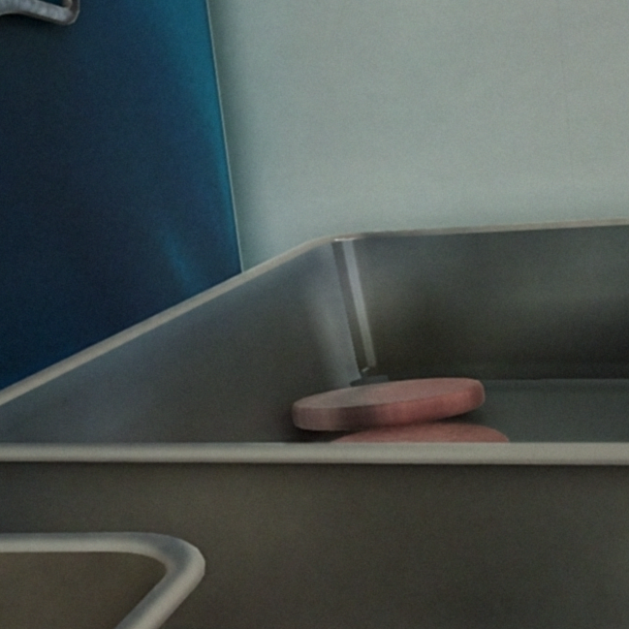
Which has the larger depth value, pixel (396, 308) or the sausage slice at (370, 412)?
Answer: pixel (396, 308)
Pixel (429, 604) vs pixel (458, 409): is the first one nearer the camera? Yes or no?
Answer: yes
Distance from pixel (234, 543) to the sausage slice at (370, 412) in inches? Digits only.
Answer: 6.3
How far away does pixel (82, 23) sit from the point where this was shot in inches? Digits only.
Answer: 18.9
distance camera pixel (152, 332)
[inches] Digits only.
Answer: 16.8
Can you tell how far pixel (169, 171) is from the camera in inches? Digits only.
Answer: 20.8
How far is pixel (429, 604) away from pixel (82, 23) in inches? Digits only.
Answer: 10.1
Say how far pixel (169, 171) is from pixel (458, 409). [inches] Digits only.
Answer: 5.4
